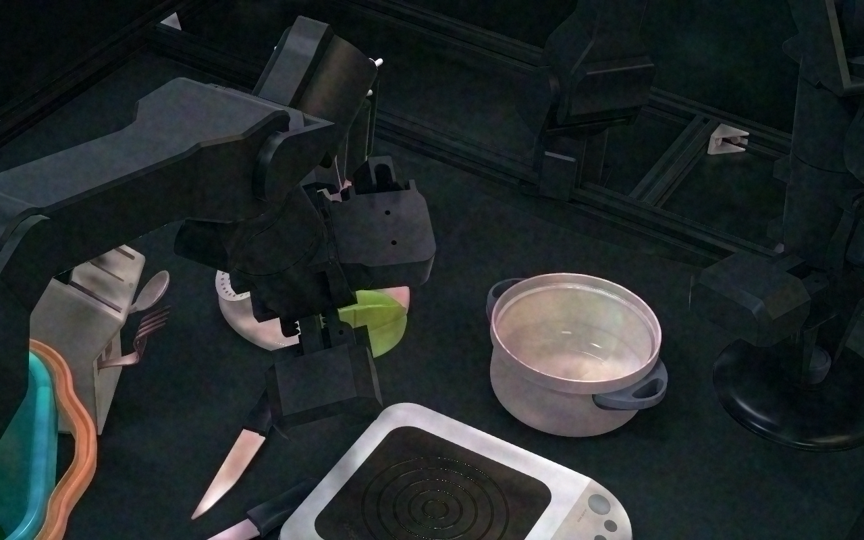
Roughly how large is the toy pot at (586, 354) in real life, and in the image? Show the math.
Real span ≈ 11.3 cm
Edge pixels: (491, 359), (659, 349)
Apparent span = sqrt((659 - 491)^2 + (359 - 349)^2) = 168 px
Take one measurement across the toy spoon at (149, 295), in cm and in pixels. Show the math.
Real span ≈ 3.3 cm
Edge pixels: (137, 311), (168, 272)
Apparent span = sqrt((168 - 137)^2 + (311 - 272)^2) = 50 px
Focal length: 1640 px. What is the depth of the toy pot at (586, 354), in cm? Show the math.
Distance from the camera = focal length * real span / apparent span = 1640 * 11.3 / 168 = 110.3 cm
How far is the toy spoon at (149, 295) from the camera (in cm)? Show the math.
Distance from the camera = focal length * real span / apparent span = 1640 * 3.3 / 50 = 108.2 cm
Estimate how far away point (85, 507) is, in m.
1.018
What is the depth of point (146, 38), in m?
1.460
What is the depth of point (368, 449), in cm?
102.8
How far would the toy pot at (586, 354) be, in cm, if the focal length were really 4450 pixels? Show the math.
Distance from the camera = focal length * real span / apparent span = 4450 * 11.3 / 168 = 299.3 cm
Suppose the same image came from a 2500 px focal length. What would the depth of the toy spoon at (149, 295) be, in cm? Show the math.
Distance from the camera = focal length * real span / apparent span = 2500 * 3.3 / 50 = 165.0 cm
